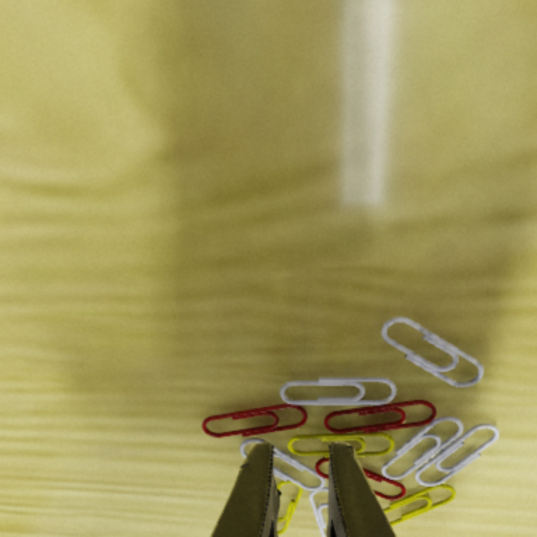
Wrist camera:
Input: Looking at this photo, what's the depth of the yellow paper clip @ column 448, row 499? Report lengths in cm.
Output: 12.6
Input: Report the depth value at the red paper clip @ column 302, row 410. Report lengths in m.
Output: 0.110
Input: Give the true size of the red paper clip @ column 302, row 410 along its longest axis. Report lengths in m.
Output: 0.029
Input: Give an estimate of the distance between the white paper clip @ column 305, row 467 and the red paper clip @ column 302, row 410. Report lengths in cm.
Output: 2.3
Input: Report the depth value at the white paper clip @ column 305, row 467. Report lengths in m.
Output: 0.121
